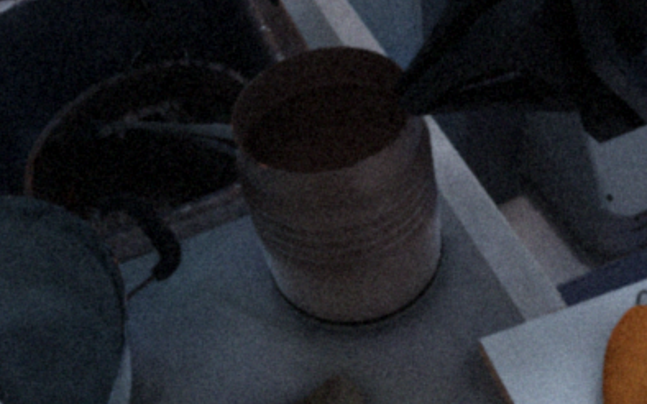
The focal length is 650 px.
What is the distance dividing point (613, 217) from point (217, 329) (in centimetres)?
73.8

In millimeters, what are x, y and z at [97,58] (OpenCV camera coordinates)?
(-312, -199, 895)

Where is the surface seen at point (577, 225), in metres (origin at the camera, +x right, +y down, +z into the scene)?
(0.418, 0.039, 1.077)

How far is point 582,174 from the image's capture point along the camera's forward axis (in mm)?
1017

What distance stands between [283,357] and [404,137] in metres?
0.18

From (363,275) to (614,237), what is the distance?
0.77 metres

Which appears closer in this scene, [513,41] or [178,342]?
[513,41]

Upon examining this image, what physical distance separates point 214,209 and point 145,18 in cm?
16.2

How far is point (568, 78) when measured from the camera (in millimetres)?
263

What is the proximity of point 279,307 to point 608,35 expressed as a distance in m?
0.30

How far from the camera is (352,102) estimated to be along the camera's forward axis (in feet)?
1.44

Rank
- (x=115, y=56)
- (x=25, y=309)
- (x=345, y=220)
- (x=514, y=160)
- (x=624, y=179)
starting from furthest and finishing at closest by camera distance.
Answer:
1. (x=514, y=160)
2. (x=624, y=179)
3. (x=115, y=56)
4. (x=25, y=309)
5. (x=345, y=220)

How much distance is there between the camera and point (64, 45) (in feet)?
2.85

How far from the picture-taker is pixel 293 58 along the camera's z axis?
1.315ft

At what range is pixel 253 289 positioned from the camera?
18.77 inches

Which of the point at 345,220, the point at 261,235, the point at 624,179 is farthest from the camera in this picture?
the point at 624,179

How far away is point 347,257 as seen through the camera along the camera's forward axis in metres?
0.38

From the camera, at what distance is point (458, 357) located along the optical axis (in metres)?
0.42

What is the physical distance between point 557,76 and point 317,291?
0.677 ft

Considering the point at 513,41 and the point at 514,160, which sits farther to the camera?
the point at 514,160

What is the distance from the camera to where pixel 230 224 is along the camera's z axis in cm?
52.1

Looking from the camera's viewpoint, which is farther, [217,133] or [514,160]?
[514,160]

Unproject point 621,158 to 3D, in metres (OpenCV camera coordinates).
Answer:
(0.454, -0.066, 0.995)
